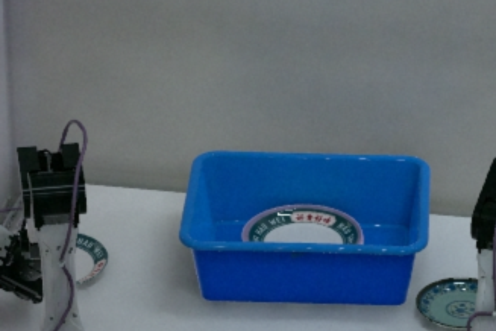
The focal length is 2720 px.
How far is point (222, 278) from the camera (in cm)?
435.6
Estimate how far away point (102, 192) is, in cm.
469.4
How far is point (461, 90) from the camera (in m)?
4.547
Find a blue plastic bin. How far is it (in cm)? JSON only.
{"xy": [389, 199], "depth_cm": 457.5}
